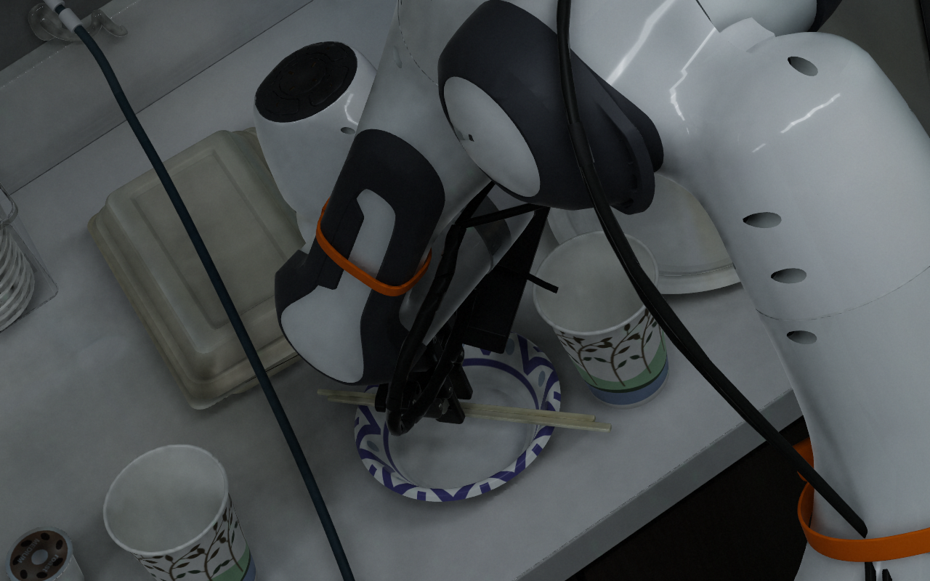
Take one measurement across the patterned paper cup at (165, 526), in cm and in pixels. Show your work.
Actual size ≈ 8.5 cm
Edge pixels: (115, 542), (233, 505)
Size in the image = sqrt((233 - 115)^2 + (542 - 505)^2) = 124 px
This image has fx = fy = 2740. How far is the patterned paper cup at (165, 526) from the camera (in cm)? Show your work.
Distance = focal length * actual size / size in the image = 2740 * 8.5 / 124 = 187.8 cm
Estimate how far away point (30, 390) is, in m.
2.111
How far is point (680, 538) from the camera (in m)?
1.998
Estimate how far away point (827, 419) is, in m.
1.290
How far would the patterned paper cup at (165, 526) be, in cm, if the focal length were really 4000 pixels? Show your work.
Distance = focal length * actual size / size in the image = 4000 * 8.5 / 124 = 274.2 cm
